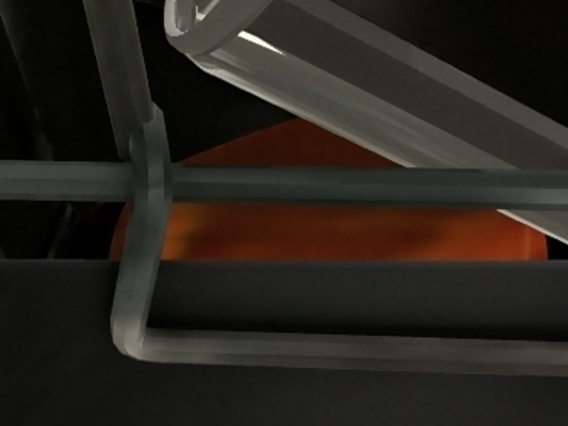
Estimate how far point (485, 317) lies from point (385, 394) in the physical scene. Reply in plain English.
1.9 centimetres or so.
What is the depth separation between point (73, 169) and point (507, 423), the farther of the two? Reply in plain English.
Point (507, 423) is 2.1 centimetres farther back.
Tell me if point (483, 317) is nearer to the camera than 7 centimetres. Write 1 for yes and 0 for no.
0
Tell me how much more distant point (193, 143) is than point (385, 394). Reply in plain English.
by 3.4 centimetres
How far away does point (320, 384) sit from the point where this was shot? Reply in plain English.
Depth: 11.8 centimetres.
